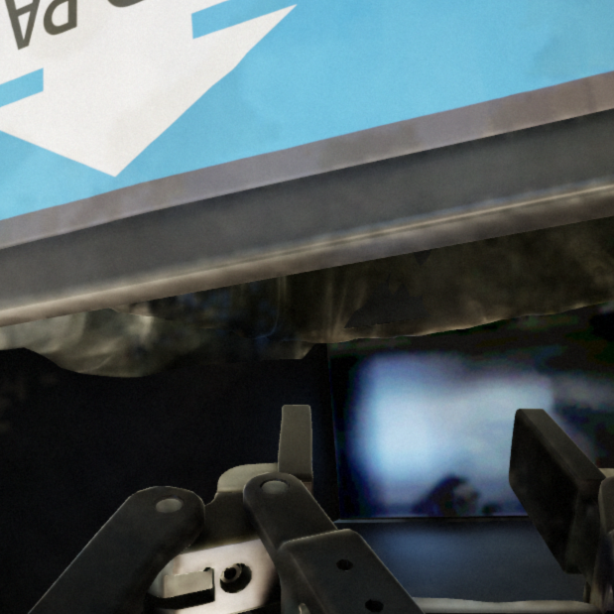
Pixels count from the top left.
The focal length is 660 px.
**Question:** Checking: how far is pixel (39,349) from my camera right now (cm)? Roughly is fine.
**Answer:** 35 centimeters

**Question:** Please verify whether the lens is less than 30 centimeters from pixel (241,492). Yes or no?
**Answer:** yes

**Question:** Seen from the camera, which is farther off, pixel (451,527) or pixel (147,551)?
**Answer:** pixel (451,527)

